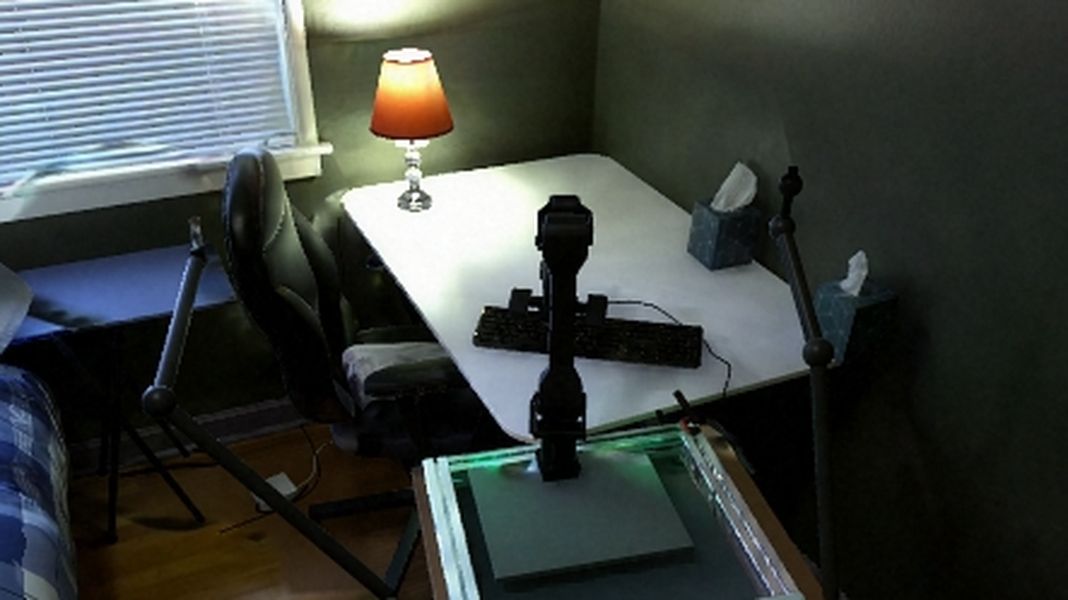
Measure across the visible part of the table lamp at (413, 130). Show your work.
Physical size ≈ 17.3 cm
Opposite edges: (371, 122), (441, 136)
Size in the image = sqrt((441 - 371)^2 + (136 - 122)^2) = 71 px
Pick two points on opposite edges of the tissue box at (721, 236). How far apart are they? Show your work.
Physical size ≈ 15.4 cm
Opposite edges: (689, 230), (756, 243)
Size in the image = sqrt((756 - 689)^2 + (243 - 230)^2) = 68 px
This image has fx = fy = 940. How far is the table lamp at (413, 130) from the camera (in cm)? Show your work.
Depth = focal length * physical size / size in the image = 940 * 17.3 / 71 = 229.0 cm
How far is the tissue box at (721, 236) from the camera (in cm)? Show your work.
Depth = focal length * physical size / size in the image = 940 * 15.4 / 68 = 212.9 cm
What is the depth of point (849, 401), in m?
2.040
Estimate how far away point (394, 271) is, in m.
2.148
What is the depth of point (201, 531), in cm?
253.8
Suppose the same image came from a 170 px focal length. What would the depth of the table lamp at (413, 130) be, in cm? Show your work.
Depth = focal length * physical size / size in the image = 170 * 17.3 / 71 = 41.4 cm
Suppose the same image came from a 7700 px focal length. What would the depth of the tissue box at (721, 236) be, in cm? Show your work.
Depth = focal length * physical size / size in the image = 7700 * 15.4 / 68 = 1743.8 cm
